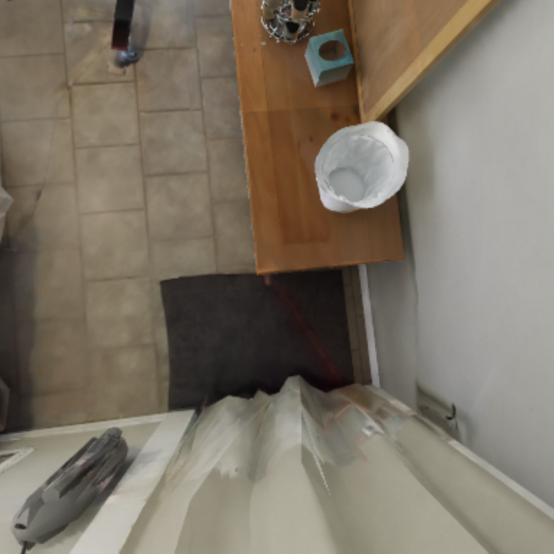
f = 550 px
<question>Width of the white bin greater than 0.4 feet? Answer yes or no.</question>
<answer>Yes</answer>
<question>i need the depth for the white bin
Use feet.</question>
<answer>About 5.2 feet</answer>
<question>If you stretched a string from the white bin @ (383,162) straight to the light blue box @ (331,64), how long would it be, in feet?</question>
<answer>About 1.2 feet</answer>
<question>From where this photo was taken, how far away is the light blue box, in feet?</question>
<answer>About 5.5 feet</answer>
